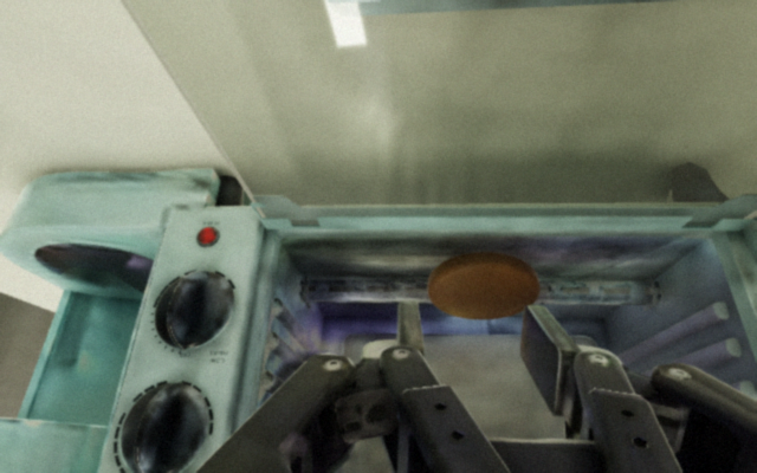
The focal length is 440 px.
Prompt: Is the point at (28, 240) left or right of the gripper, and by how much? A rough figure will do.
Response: 24 centimetres left

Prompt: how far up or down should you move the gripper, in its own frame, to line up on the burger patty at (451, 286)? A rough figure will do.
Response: 2 centimetres down

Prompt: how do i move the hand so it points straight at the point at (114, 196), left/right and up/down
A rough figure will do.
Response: 19 centimetres left, then 3 centimetres up

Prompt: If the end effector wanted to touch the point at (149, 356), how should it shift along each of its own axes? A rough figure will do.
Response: 14 centimetres left, then 3 centimetres down, then 3 centimetres forward

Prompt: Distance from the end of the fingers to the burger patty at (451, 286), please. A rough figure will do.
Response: Approximately 10 centimetres

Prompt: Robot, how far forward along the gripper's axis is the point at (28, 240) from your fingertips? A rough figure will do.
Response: Approximately 9 centimetres

